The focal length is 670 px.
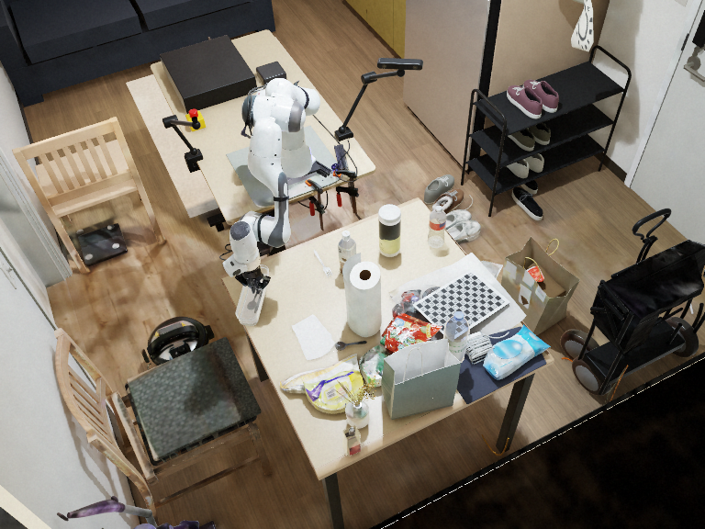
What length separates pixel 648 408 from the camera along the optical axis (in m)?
3.02

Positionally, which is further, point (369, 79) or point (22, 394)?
point (369, 79)

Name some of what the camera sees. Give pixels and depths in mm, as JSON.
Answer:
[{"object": "paper shopping bag", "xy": [415, 375], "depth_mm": 2221}, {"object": "shoe rack", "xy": [491, 140], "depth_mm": 3646}, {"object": "folding wagon", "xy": [676, 270], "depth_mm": 2570}, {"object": "wooden chair", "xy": [78, 402], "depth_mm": 2275}, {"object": "black box", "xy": [208, 84], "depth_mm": 3187}]

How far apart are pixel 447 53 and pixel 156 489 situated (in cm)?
261.4

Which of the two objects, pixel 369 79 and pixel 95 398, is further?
pixel 369 79

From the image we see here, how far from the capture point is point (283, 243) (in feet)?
7.63

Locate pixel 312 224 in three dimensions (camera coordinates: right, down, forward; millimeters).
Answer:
(-226, -226, 3809)

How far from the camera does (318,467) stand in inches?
83.24

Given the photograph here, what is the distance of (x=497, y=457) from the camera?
2.90 metres

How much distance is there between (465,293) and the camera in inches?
97.74

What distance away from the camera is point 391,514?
9.069 ft

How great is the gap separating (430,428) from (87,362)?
1466 millimetres

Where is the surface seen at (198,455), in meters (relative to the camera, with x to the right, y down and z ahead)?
(-0.579, 0.717, 2.535)

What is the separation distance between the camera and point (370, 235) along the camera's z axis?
107.09 inches

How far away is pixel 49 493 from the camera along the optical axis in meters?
1.66

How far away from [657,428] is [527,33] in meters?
1.98

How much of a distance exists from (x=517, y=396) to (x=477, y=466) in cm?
52.0

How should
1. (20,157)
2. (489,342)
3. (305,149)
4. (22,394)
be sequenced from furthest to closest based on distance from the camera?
(20,157), (305,149), (489,342), (22,394)
